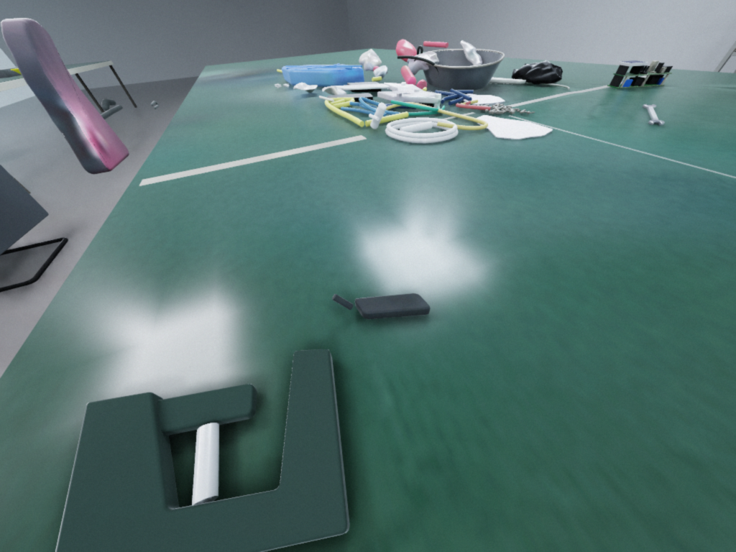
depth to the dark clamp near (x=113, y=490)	0.088 m.
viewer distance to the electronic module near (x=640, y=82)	0.510 m.
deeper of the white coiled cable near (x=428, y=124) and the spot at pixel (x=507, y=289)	The white coiled cable near (x=428, y=124).
